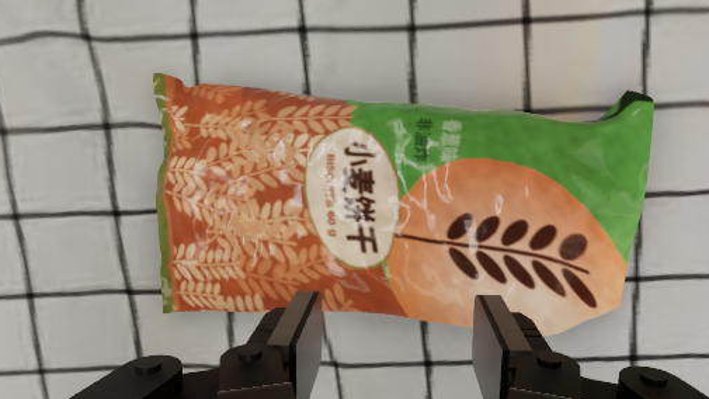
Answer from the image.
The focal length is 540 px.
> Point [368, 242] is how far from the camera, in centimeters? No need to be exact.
Somewhere near 21 cm.
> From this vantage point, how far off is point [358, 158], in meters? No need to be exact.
Somewhere near 0.21 m.
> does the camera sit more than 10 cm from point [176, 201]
Yes
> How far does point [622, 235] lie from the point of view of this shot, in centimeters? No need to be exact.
It's about 22 cm away.
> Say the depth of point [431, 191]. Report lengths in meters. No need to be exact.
I'd say 0.20 m.
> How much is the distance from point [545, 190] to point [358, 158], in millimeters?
Estimated: 73 mm.
